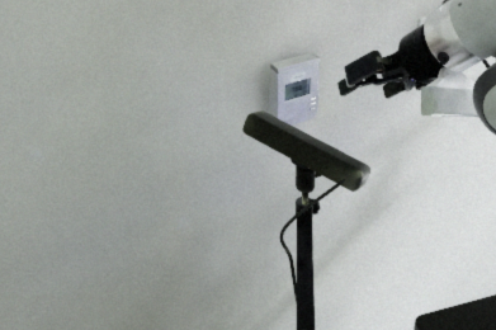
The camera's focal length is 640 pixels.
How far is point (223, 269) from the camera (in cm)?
121.8
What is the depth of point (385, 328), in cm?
169.7
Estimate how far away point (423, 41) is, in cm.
83.7
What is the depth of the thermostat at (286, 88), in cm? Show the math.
Real span ≈ 8.6 cm
Edge pixels: (268, 88), (319, 88)
Apparent span = 319 - 268 = 51 px
Depth = focal length · real span / apparent span = 640 · 8.6 / 51 = 107.9 cm
